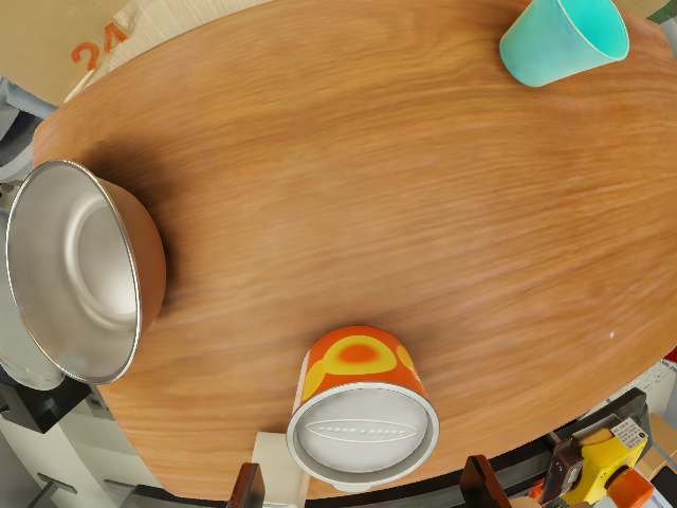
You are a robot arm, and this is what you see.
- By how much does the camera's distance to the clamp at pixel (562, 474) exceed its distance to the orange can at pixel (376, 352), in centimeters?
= 2.4
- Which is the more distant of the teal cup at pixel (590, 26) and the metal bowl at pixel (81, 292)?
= metal bowl
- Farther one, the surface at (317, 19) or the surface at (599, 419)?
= surface at (599, 419)
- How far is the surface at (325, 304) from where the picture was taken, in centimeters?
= 16.0
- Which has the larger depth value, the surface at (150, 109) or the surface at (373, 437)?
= surface at (150, 109)
